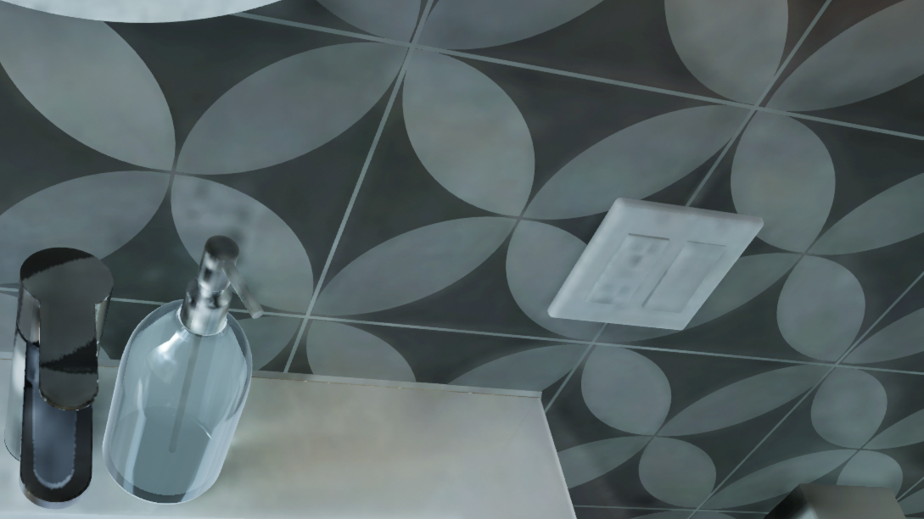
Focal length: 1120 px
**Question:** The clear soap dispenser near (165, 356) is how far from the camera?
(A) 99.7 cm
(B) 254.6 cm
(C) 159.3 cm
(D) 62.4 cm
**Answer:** (D)

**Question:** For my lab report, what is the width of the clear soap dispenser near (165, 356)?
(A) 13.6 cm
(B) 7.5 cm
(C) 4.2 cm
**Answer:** (B)

